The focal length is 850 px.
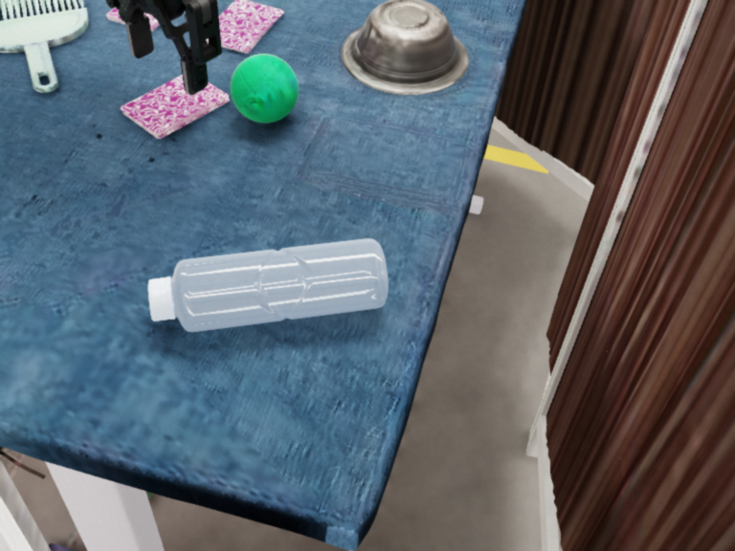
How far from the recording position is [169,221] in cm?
73.0

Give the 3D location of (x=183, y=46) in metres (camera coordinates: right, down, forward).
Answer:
(-0.161, -0.201, 0.745)

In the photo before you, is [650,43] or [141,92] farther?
[650,43]

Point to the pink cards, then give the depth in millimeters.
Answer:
(248, 19), 931 millimeters

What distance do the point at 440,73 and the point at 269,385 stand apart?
0.410 meters

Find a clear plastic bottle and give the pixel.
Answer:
(269, 282)

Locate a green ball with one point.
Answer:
[256, 86]

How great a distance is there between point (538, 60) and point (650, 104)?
2.279 feet

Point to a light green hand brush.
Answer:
[13,36]

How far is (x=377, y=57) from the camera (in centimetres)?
86.4

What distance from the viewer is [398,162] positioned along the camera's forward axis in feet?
2.609

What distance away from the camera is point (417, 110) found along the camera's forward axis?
848 millimetres

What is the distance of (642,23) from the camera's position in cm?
141.8

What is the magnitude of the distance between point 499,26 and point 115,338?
1.850ft

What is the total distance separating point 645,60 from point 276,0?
1.442 feet

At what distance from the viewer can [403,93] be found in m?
0.862

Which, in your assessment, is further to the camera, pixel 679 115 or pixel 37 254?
pixel 679 115

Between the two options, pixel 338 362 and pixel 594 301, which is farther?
pixel 594 301

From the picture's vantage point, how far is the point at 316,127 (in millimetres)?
822

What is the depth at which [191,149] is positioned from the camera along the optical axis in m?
0.792

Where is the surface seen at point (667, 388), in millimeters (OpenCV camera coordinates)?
(291, 110, 826)
